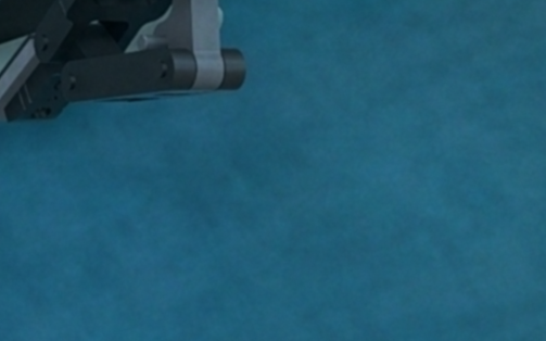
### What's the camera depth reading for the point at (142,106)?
roughly 31.2 inches

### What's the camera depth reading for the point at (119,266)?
roughly 30.1 inches

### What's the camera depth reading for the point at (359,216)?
roughly 30.9 inches

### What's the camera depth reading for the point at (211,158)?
roughly 31.0 inches

